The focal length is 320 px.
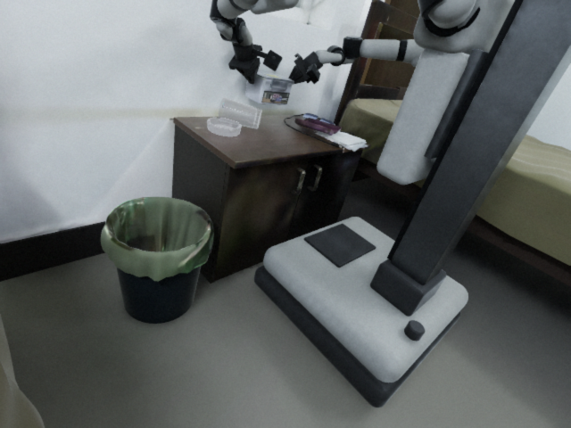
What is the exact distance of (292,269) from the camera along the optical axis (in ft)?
2.880

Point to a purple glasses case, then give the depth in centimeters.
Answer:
[311,125], 107.7 centimeters

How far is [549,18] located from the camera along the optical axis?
52.5 centimetres

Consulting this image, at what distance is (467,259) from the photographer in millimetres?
1496

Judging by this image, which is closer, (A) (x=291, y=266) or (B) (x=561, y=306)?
(A) (x=291, y=266)

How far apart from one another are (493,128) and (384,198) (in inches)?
50.32

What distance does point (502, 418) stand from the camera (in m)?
0.842

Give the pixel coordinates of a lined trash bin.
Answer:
(136, 237)

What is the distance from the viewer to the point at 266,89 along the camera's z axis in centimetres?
100.9

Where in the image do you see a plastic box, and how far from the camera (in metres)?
(263, 85), 0.995 metres

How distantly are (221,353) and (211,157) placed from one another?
20.08 inches

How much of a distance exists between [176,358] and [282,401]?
0.276m

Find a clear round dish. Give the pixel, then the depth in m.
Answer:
(225, 129), 0.885 m

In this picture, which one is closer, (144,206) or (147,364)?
(147,364)

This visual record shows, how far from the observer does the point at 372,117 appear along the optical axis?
4.091ft

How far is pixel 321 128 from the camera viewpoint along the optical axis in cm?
105.9

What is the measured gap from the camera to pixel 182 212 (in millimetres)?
904

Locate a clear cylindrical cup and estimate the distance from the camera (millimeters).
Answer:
(242,110), 962 millimeters

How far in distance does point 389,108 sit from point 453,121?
763 millimetres

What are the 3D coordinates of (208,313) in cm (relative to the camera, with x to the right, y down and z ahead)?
(-22.2, 28.6, 91.8)

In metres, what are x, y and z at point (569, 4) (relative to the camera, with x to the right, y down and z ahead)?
(0.448, -0.331, 0.505)

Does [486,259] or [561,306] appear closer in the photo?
[561,306]
